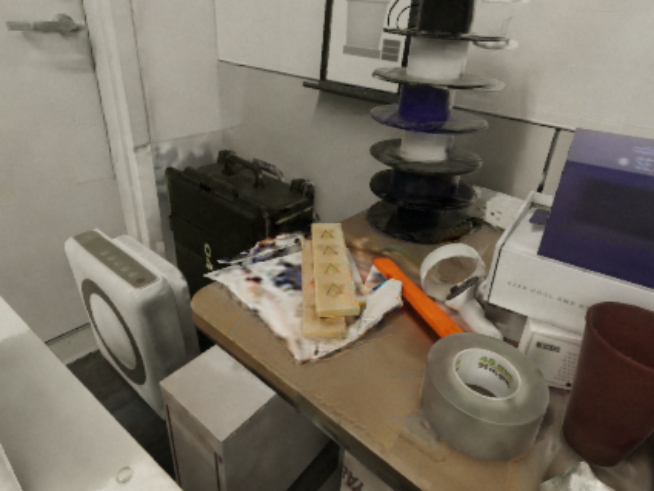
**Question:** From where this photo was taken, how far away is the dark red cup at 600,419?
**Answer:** 35.7 cm

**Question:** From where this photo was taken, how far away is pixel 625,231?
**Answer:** 37.4 cm

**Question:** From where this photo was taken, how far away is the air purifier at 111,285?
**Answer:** 104.4 cm

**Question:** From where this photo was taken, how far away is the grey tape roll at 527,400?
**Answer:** 38.5 cm

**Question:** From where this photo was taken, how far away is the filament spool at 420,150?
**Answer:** 70.0 cm

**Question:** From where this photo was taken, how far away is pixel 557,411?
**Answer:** 43.6 cm

